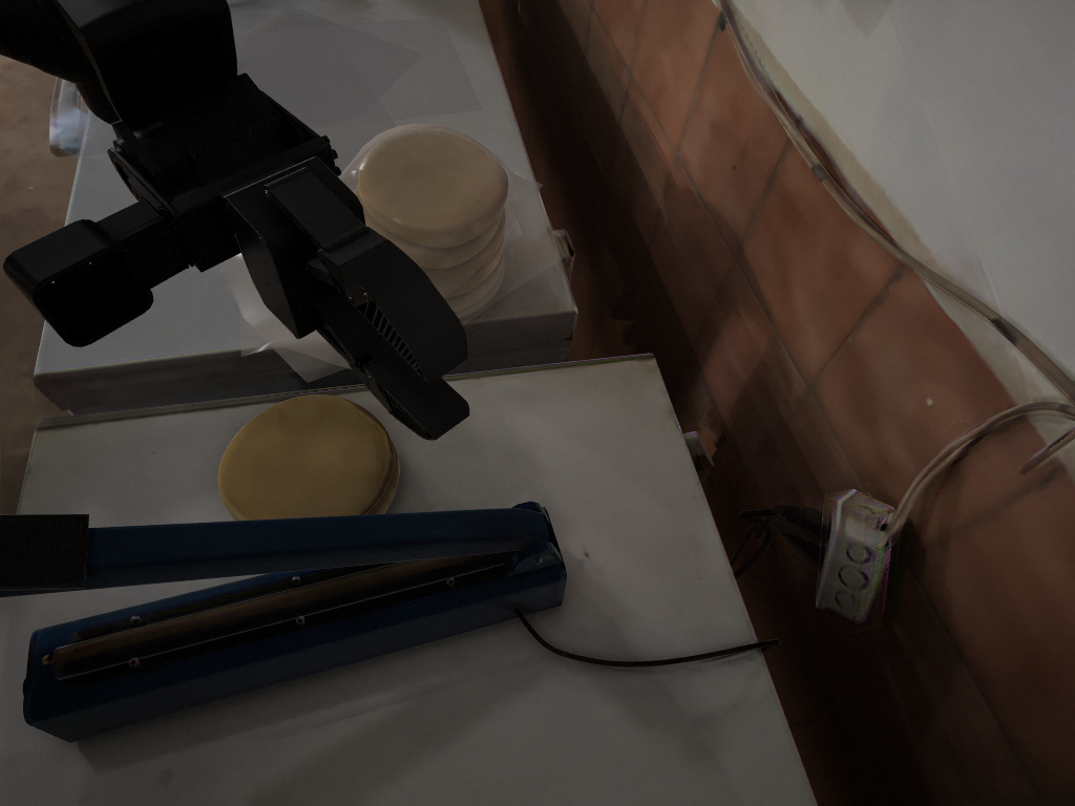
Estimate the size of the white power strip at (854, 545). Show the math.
Actual size ~ 12.7 cm
Endpoints: (846, 628), (860, 492)
Apparent size = sqrt((860 - 846)**2 + (628 - 492)**2) = 137 px
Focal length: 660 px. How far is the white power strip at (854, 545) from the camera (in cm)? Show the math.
Depth = focal length * actual size / apparent size = 660 * 12.7 / 137 = 61.2 cm
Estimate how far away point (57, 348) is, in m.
0.675
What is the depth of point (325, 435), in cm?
59.7
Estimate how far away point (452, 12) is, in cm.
109.1
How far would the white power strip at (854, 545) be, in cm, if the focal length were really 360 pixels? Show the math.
Depth = focal length * actual size / apparent size = 360 * 12.7 / 137 = 33.4 cm
